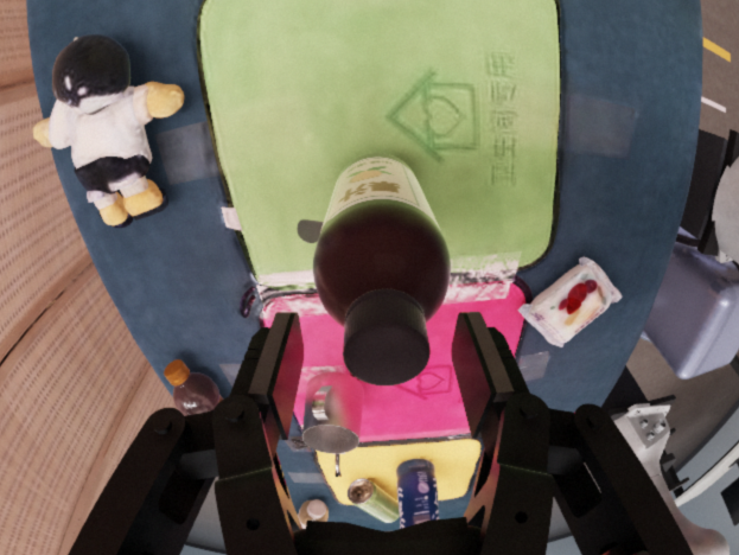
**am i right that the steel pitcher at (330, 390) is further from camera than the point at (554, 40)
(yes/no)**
yes

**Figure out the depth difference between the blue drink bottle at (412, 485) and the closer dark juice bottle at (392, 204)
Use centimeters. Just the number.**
31

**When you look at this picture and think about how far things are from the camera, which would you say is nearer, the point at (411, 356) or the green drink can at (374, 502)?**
point at (411, 356)

